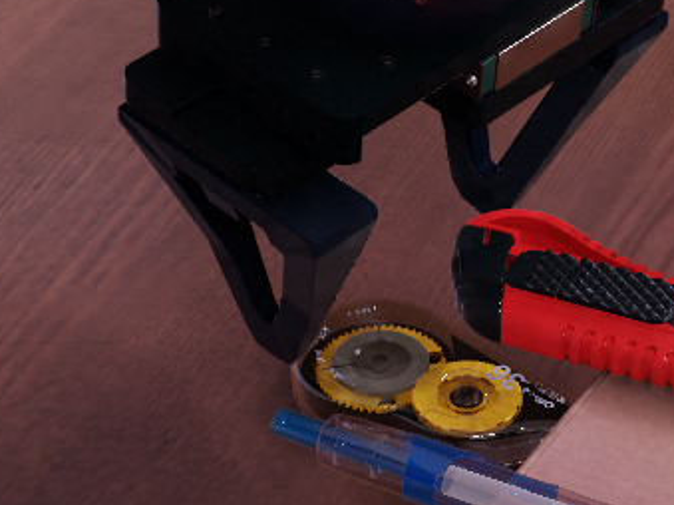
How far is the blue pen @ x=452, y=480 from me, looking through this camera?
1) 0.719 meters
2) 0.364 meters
2
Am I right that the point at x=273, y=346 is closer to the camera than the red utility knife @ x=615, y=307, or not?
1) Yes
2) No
2
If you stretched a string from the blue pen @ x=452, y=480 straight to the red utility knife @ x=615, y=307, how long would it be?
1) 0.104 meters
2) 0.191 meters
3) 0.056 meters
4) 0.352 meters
3
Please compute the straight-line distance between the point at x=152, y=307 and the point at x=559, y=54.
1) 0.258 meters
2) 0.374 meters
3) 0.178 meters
3
